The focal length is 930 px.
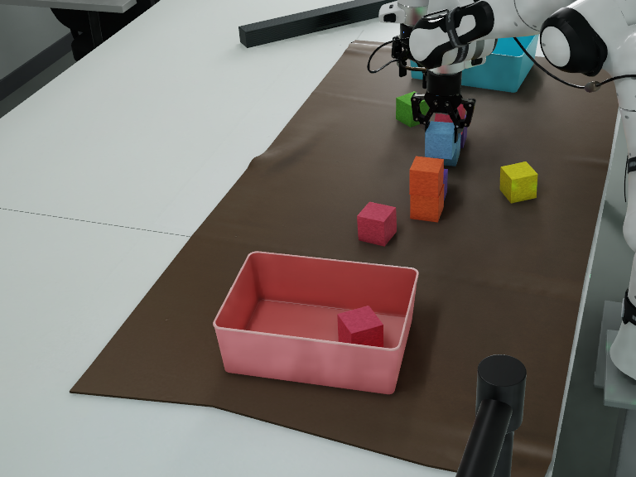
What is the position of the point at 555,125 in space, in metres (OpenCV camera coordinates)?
(0.603, -0.287, 2.373)

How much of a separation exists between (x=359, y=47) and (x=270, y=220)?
3.232ft

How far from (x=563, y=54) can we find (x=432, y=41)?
36.9 cm

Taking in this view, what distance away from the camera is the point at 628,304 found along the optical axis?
1.673 m

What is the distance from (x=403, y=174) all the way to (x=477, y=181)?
173 millimetres

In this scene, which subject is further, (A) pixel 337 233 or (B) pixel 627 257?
(B) pixel 627 257

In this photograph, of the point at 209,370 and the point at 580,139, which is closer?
the point at 209,370

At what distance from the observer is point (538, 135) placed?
2.332m

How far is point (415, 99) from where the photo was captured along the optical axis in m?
2.063

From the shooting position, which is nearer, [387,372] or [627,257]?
[387,372]

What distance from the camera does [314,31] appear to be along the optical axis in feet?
9.705

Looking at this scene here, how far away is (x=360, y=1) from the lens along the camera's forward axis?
9.913 feet

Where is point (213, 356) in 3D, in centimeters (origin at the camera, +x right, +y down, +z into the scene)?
(-18.8, 21.2, 167.9)

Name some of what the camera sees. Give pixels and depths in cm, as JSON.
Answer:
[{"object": "orange block", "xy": [430, 168], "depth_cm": 196.6}, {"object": "yellow block", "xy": [521, 179], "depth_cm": 204.0}, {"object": "pink block", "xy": [383, 224], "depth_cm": 191.9}, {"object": "pink bin", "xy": [302, 307], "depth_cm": 178.3}, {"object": "blue block", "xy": [443, 145], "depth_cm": 208.1}]

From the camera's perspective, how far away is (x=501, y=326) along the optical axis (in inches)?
67.65

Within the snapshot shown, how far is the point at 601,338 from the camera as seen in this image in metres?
2.777

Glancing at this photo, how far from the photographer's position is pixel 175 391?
160.7 cm

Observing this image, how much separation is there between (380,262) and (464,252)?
176 millimetres
